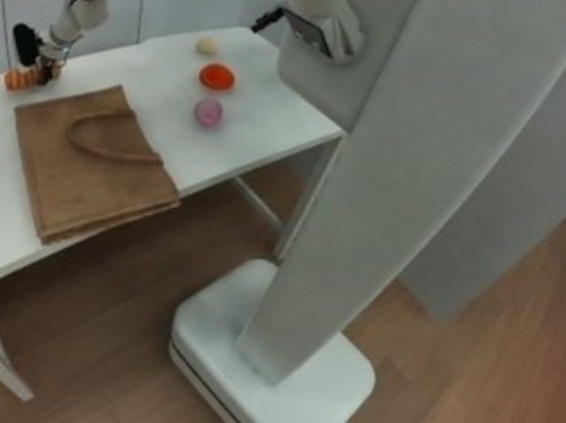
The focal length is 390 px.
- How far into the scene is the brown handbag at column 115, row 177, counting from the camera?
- Approximately 65.9 cm.
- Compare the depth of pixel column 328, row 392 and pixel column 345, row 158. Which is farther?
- Pixel column 328, row 392.
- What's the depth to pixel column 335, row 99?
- Approximately 50.5 cm.
